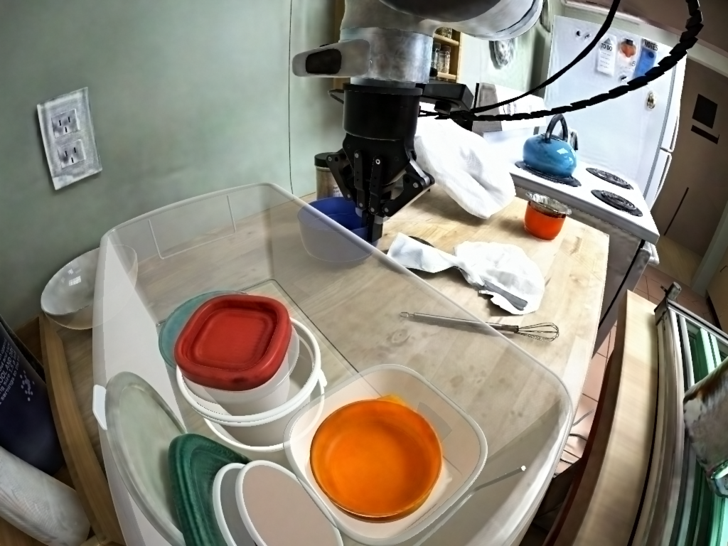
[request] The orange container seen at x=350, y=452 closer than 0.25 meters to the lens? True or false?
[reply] True
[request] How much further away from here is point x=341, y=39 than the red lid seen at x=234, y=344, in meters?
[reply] 0.063
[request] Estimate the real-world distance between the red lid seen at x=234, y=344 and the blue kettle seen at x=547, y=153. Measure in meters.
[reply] 0.979
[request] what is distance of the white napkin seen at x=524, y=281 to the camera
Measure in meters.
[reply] 0.360
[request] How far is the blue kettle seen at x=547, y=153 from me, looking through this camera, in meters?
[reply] 0.803
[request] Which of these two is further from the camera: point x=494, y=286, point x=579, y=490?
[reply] point x=494, y=286
